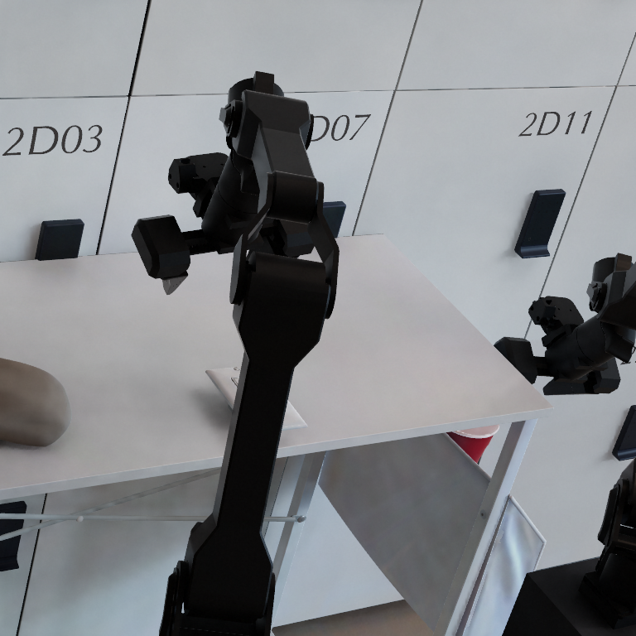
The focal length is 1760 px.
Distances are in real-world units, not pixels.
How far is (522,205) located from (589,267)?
21.4 centimetres

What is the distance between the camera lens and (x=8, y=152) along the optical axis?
79.37 inches

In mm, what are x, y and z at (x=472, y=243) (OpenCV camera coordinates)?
(220, -105, 2503)

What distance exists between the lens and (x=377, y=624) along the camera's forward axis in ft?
9.465

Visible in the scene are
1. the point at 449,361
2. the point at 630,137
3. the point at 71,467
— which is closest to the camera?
the point at 71,467

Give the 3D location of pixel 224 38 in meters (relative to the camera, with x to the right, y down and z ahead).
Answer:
(-0.111, -0.330, 2.077)

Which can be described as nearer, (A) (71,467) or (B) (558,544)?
(A) (71,467)

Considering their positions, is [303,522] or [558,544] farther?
[558,544]

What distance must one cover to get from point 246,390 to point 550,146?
112.7 centimetres

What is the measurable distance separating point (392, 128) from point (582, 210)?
1.372 feet

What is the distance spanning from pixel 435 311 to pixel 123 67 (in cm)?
51.5

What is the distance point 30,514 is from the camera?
2300 millimetres

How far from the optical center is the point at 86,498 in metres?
2.401

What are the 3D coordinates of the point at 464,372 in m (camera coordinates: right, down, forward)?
(0.178, 0.066, 2.138)

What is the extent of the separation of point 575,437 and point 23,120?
125.5 centimetres

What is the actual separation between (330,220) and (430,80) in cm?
22.5

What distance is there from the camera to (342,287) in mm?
2238

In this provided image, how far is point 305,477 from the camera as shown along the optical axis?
2551 millimetres

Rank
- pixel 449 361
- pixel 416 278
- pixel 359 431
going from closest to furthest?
pixel 359 431 < pixel 449 361 < pixel 416 278

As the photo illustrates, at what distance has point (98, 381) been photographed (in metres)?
1.934

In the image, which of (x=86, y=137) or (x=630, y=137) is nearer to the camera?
(x=86, y=137)

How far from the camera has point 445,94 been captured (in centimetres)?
231.0

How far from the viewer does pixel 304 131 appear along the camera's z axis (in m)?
1.613
